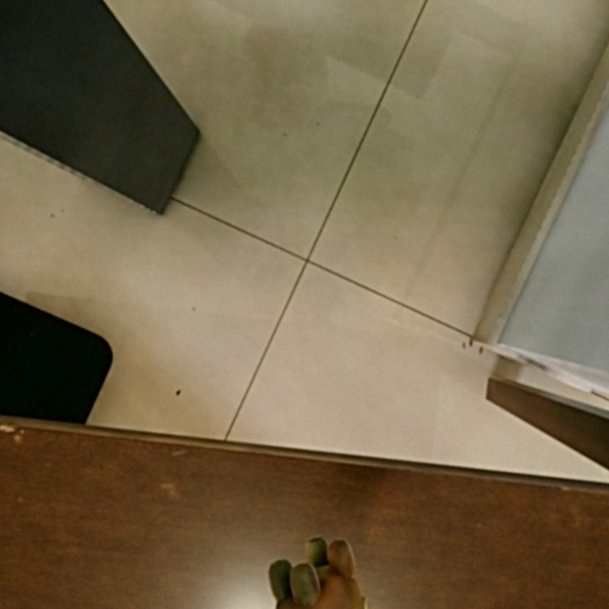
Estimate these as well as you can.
From the viewpoint of this photo, the surface at (536, 421) is 74.7 cm away.
The keys at (312, 600) is at a depth of 15.0 cm.
The distance between the lens and the surface at (420, 372) is 99.7 cm.
In the comparison between the surface at (137, 156) and the surface at (189, 577), the closer to the camera is the surface at (189, 577).
Between the surface at (94, 177) and the surface at (214, 458), the object deeper in the scene is the surface at (94, 177).
The direct distance between the surface at (137, 156) and the keys at (312, 600) works out to 72.6 cm.
In this image, the depth of the surface at (433, 479) is roughly 26.1 cm.
